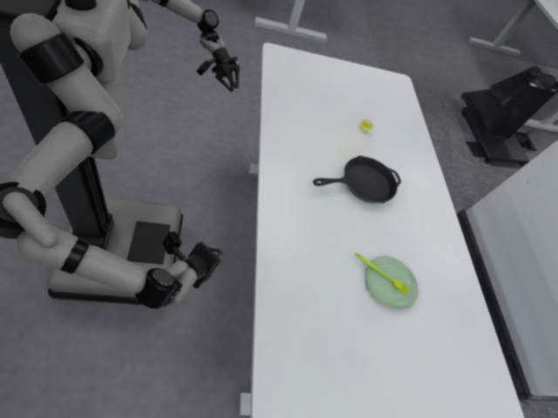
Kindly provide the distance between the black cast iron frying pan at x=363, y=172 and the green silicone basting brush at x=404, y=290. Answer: about 48.6 cm
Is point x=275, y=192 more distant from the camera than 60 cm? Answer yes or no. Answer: yes
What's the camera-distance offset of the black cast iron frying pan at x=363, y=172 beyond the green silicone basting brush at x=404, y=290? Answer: about 25.9 cm
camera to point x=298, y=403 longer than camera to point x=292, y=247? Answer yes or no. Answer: no
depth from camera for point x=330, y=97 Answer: about 163.7 cm
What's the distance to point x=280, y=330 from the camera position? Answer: about 100.0 cm
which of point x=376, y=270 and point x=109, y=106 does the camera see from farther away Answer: point x=376, y=270
